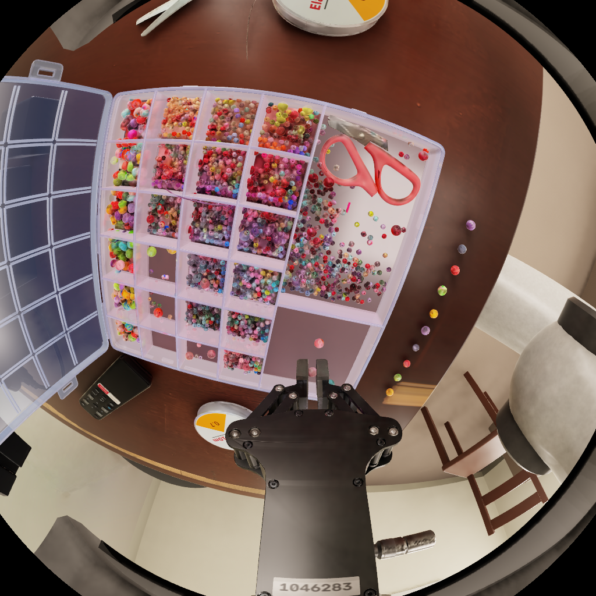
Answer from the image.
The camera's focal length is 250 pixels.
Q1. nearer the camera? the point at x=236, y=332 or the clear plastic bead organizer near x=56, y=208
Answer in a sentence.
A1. That's the clear plastic bead organizer near x=56, y=208.

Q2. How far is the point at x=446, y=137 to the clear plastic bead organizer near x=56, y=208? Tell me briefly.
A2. Looks like 235 millimetres.

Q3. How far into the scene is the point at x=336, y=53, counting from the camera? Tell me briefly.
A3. Maybe 96 millimetres.

